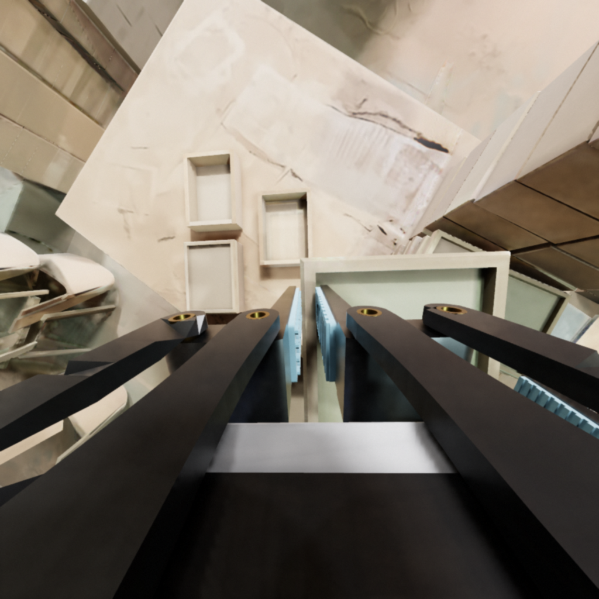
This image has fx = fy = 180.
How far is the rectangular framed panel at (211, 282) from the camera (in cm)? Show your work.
Real span ≈ 17.7 cm
Edge pixels: (210, 240), (213, 314)
Span in pixels = sqrt((213 - 210)^2 + (314 - 240)^2) = 74 px
Depth = focal length * real span / span in pixels = 180 * 17.7 / 74 = 43.1 cm
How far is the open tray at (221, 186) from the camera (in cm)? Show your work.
Real span ≈ 13.7 cm
Edge pixels: (184, 191), (241, 189)
Span in pixels = sqrt((241 - 184)^2 + (191 - 189)^2) = 57 px
Depth = focal length * real span / span in pixels = 180 * 13.7 / 57 = 43.3 cm
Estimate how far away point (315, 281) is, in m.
0.115
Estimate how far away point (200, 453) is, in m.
0.016
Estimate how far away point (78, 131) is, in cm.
109.9
